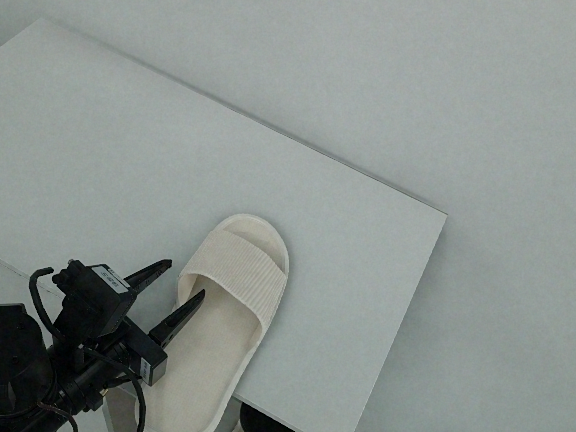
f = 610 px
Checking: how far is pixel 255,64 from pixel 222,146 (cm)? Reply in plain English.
The distance is about 10.6 centimetres.
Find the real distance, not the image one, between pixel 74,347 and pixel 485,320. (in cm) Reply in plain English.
Somewhere around 59.3 centimetres.
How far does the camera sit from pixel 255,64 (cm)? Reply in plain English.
It's 70.7 centimetres away.
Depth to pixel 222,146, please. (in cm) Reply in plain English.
Around 74.2 centimetres.
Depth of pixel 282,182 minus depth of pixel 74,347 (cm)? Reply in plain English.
My estimate is 27.7 centimetres.
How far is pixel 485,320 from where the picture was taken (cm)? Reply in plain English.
Depth: 85.0 centimetres.
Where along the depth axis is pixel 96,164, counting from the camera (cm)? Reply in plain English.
About 69.6 centimetres.
